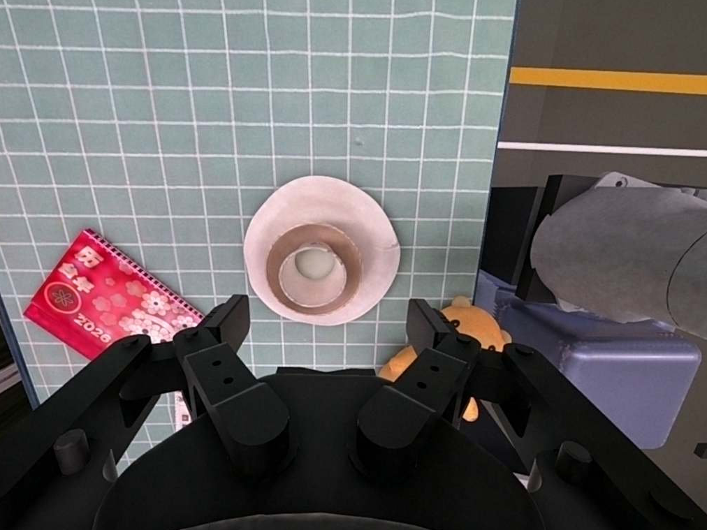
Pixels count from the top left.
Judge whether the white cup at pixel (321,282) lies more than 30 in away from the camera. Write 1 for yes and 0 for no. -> 0
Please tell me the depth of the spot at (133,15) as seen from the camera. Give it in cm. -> 27.9 cm.
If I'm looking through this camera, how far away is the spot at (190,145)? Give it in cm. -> 32.0 cm.
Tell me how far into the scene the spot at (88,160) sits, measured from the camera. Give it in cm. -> 31.1 cm.
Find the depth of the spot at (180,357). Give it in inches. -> 3.2 in.
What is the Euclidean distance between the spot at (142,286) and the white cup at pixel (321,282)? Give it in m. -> 0.251 m.
